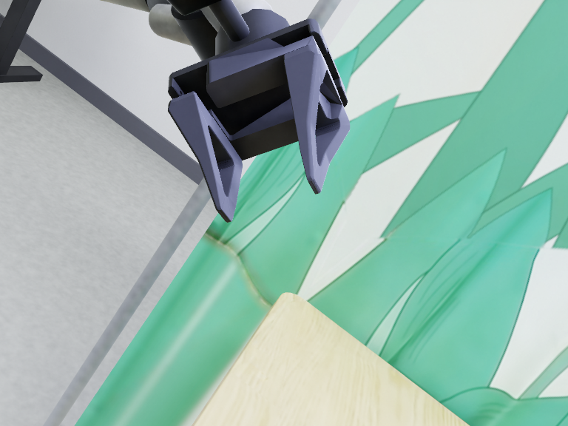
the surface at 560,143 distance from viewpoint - 57.9 cm
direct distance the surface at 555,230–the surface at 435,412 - 23.8 cm
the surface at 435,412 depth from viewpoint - 65.8 cm
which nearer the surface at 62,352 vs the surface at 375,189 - the surface at 375,189
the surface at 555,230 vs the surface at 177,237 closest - the surface at 555,230
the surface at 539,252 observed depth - 62.4 cm
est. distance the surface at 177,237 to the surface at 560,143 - 47.2 cm
